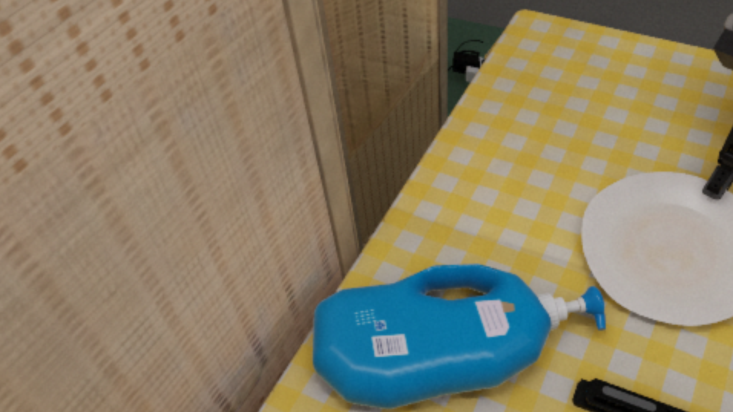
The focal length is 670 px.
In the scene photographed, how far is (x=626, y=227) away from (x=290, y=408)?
44.8 centimetres

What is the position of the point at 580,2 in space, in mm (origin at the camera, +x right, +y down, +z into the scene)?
(742, -705, 2326)

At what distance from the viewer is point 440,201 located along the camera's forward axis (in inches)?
34.39

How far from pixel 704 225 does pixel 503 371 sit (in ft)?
1.07

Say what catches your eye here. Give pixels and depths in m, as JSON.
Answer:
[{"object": "white plate", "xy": [664, 248], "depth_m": 0.785}, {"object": "blue detergent bottle", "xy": [350, 325], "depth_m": 0.695}]

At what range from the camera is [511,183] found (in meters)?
0.88

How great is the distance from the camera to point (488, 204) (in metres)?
0.86

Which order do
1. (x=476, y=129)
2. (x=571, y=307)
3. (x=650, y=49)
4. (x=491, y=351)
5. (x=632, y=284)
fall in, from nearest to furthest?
(x=491, y=351) < (x=571, y=307) < (x=632, y=284) < (x=476, y=129) < (x=650, y=49)

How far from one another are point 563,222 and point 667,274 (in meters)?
0.13

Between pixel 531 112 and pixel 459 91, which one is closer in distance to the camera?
pixel 531 112

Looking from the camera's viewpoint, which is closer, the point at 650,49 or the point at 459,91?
the point at 650,49

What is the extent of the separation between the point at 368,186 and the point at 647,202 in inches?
31.90

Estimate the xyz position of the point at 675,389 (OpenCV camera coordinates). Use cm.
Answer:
(31.8, 18.9, 68.4)

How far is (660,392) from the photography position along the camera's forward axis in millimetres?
683

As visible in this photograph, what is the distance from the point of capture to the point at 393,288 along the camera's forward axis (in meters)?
0.72

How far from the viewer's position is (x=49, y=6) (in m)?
0.38

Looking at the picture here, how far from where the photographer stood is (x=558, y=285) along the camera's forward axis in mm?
777

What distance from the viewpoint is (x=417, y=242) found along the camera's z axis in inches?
32.93
